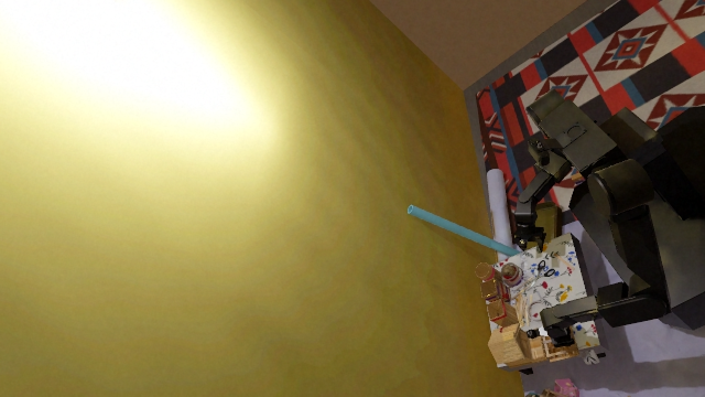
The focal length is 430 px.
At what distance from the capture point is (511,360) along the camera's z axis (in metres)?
1.61

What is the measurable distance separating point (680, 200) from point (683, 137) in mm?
342

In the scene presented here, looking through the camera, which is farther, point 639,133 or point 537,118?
point 537,118

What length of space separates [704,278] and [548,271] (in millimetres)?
526

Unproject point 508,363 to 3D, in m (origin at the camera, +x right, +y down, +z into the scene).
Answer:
(0.604, 0.639, 1.661)

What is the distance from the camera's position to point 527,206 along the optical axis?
1687 mm

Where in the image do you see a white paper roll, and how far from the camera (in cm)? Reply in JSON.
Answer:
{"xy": [498, 191], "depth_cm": 231.7}

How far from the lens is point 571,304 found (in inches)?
54.04

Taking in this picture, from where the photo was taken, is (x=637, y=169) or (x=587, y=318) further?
(x=587, y=318)

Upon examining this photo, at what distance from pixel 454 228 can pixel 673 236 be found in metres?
0.76

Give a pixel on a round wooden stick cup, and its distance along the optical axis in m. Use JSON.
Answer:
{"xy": [483, 274], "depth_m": 1.926}

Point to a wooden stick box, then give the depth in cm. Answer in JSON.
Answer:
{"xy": [501, 319], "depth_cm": 171.8}

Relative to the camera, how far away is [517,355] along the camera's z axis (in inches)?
62.76

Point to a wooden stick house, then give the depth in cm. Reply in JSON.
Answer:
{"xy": [516, 340], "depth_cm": 158.3}

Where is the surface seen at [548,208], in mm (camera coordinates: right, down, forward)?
(967, 52, 2118)

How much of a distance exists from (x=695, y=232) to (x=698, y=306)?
0.23 meters

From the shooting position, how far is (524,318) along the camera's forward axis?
1737 mm

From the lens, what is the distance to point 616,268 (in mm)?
1514

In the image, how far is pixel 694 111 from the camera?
1567mm

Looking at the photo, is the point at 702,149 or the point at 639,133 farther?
the point at 702,149

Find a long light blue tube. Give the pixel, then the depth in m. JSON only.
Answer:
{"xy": [466, 234], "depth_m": 1.883}

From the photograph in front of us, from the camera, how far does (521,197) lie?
170.3 cm
